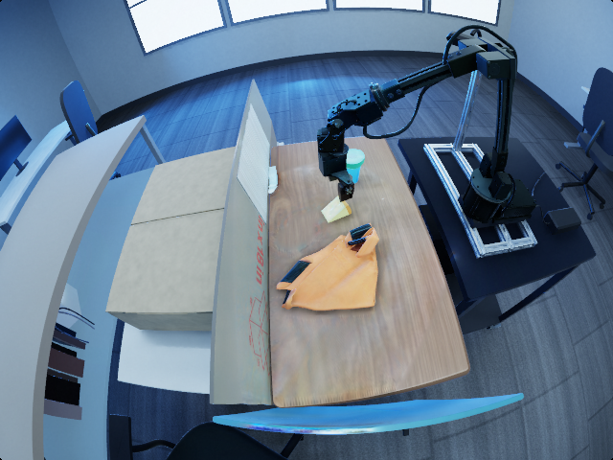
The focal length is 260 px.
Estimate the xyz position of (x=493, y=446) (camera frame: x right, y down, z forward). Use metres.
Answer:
(0.856, 0.987, 0.687)

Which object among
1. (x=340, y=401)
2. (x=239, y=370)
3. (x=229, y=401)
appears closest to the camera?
(x=229, y=401)

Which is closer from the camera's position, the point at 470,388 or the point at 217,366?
the point at 217,366

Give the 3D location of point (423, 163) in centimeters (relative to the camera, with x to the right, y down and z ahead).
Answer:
(33.4, -19.0, 68.3)

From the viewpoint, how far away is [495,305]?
3.156ft

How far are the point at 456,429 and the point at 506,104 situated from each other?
4.048 ft

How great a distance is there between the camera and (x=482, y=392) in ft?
2.828

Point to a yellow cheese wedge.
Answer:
(331, 210)

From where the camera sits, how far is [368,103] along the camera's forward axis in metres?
0.336

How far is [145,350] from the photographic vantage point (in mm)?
537

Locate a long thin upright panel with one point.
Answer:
[239,300]

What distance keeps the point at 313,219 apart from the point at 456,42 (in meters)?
0.512

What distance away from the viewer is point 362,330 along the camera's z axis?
0.424 m

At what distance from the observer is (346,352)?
40.5 cm

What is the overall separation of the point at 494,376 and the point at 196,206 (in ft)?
4.654

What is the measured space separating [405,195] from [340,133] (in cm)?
27.4

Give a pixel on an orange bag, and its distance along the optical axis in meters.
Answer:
(348, 279), 0.466 meters

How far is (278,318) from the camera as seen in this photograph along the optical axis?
1.490ft

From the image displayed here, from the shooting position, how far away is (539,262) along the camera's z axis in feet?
1.501

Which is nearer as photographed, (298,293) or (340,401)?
(340,401)
